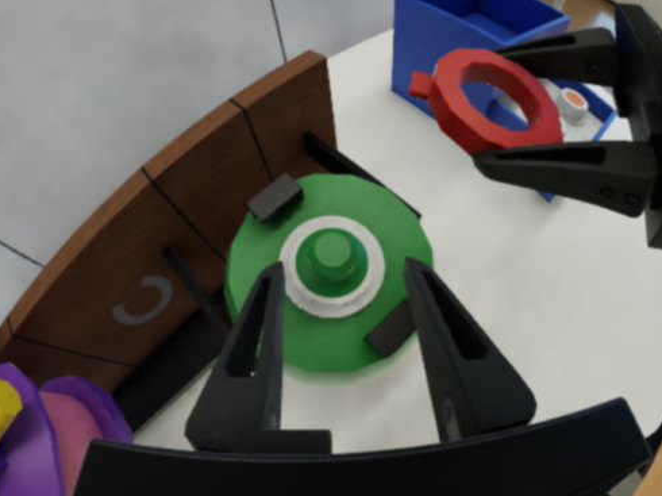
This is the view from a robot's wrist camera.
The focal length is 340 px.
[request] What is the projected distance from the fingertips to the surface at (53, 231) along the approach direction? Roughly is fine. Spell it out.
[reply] Nineteen centimetres
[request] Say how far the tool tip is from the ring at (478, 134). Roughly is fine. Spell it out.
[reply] Seven centimetres
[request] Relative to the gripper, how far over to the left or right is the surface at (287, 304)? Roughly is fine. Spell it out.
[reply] Two centimetres left
